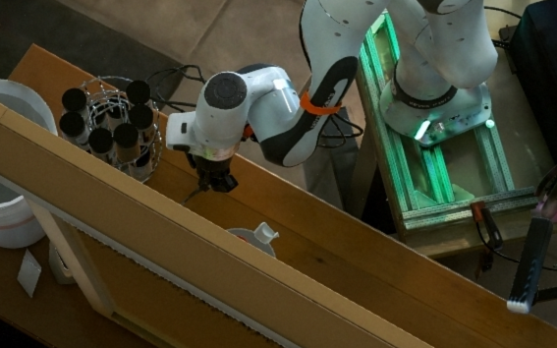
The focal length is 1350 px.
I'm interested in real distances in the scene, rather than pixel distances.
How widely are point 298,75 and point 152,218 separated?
7.446 ft

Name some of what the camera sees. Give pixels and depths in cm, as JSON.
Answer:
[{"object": "small white wedge", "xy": [27, 266], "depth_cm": 243.2}, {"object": "mirror", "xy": [180, 296], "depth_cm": 191.4}, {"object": "spice jar", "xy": [140, 91], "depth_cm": 240.8}]

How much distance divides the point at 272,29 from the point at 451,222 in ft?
3.992

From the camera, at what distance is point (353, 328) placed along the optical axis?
4.586 feet

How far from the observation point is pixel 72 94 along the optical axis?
2.401m

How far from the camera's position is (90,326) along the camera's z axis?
8.172ft

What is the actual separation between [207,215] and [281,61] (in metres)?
1.183

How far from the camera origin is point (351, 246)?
2.566 meters

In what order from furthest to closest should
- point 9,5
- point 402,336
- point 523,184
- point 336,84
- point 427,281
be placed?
1. point 9,5
2. point 523,184
3. point 427,281
4. point 336,84
5. point 402,336

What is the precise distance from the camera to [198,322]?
80.24 inches

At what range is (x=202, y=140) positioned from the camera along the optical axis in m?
2.321

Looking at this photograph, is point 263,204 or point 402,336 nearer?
point 402,336

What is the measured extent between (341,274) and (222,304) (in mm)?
1142

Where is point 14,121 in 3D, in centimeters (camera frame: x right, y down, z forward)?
(-28.7, -5.7, 146.7)

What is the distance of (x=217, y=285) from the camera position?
4.631ft

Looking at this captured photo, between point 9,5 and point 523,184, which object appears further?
point 9,5

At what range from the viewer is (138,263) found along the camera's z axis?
1.863 metres

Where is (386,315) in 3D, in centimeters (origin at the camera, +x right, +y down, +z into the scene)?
(20.1, 26.2, 252.0)
